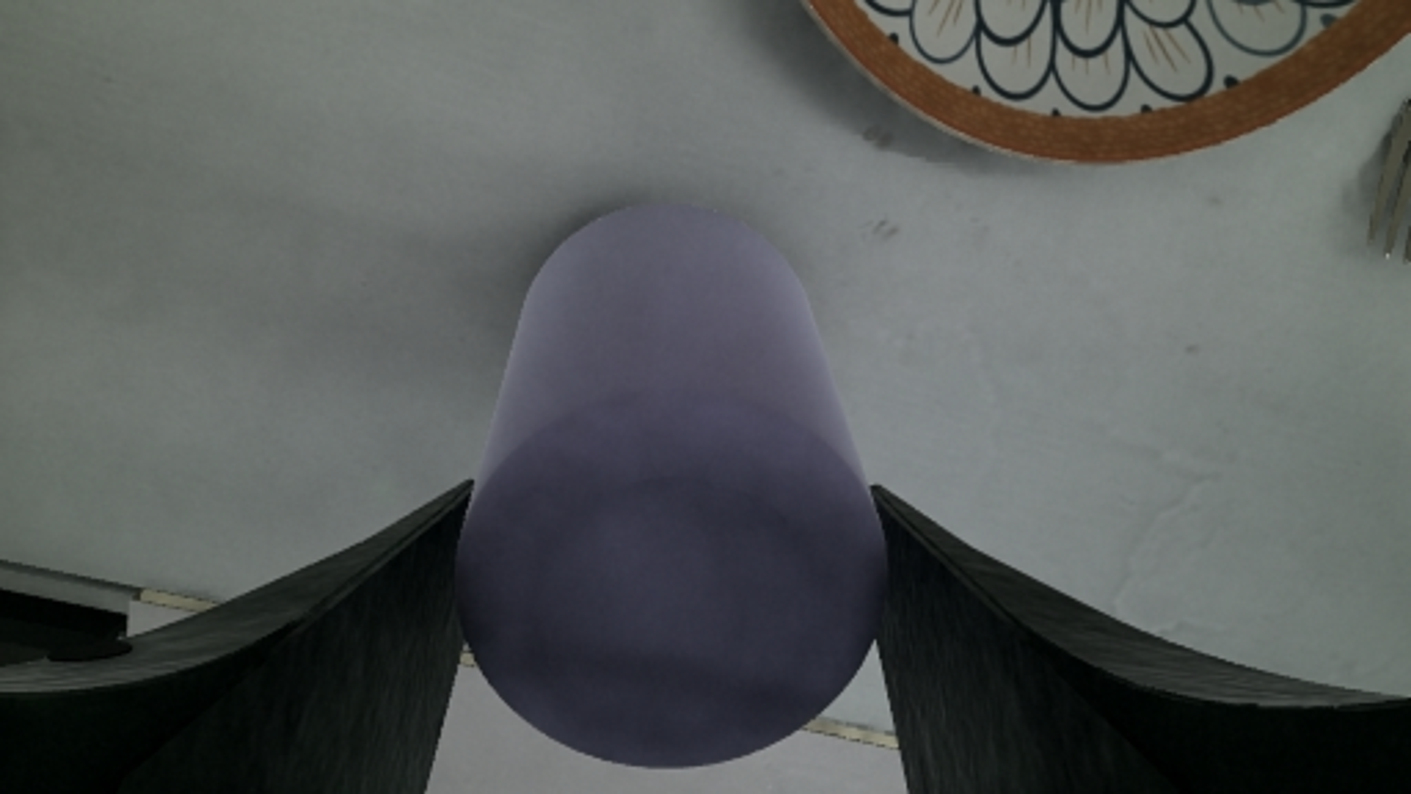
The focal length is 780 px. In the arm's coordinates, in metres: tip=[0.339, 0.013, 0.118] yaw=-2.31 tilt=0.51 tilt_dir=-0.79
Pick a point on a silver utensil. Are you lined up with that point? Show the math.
Silver utensil: at (1387, 180)
Spot straight below the gripper: (668, 312)
Gap right in the picture ≈ 0.212 m
Gap up in the picture ≈ 0.045 m
Picture right, in the arm's axes = (cos(yaw), sin(yaw)) = (cos(-2.31), sin(-2.31)) = (-0.674, -0.739)
Picture up, in the arm's axes = (-sin(yaw), cos(yaw)) = (0.739, -0.674)
Move = gap right × picture right + gap up × picture up = 0.212 × (-0.674, -0.739) + 0.045 × (0.739, -0.674) = (-0.110, -0.187) m
Target = tip + move = (0.339, 0.013) + (-0.110, -0.187) = (0.229, -0.174) m
Length of the move = √((-0.110)² + (-0.187)²) = 0.217 m
Lined up (within 0.02 m)? 0.217 ≥ 0.02, so no
